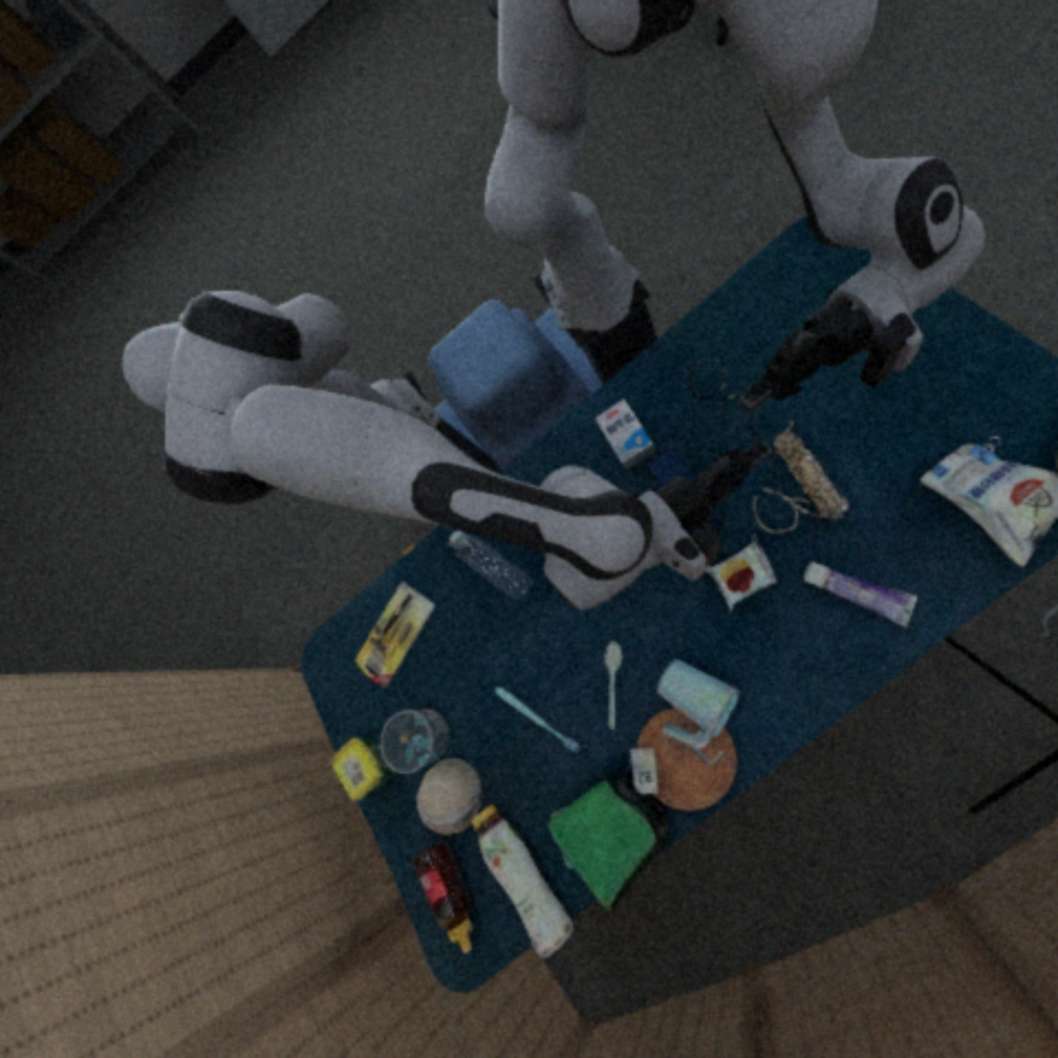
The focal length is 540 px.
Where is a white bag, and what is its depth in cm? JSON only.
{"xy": [1010, 494], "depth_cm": 76.6}
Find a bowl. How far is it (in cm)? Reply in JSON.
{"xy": [448, 803], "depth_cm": 89.8}
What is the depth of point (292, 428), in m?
0.488
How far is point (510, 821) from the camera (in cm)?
91.5
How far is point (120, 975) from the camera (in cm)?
84.4
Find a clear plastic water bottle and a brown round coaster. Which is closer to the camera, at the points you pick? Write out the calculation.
Clear plastic water bottle: pixel (519, 585), depth ≈ 95.6 cm
Brown round coaster: pixel (693, 779), depth ≈ 83.9 cm
Comparison: 83.9 < 95.6
Closer to the camera: brown round coaster
